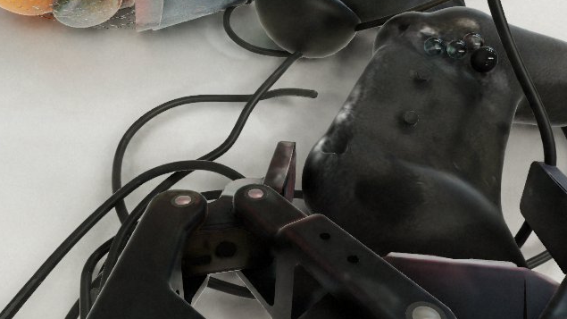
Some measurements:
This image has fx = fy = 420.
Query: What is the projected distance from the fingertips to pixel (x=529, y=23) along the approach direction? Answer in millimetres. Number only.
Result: 113
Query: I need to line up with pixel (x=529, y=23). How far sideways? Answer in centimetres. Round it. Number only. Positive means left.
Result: -9
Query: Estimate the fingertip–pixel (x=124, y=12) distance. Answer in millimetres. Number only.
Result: 190
